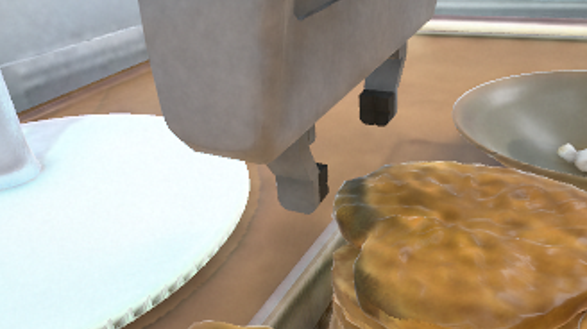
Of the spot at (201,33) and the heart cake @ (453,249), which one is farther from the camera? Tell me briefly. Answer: Looks like the heart cake @ (453,249).
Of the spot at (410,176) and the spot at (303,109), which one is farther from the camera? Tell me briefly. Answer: Looks like the spot at (410,176).
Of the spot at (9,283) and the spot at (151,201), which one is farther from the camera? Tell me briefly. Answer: Looks like the spot at (151,201).
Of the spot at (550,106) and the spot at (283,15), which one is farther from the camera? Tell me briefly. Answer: Looks like the spot at (550,106).
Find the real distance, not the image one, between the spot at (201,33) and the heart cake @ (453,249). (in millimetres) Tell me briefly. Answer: Around 133mm, point to point.
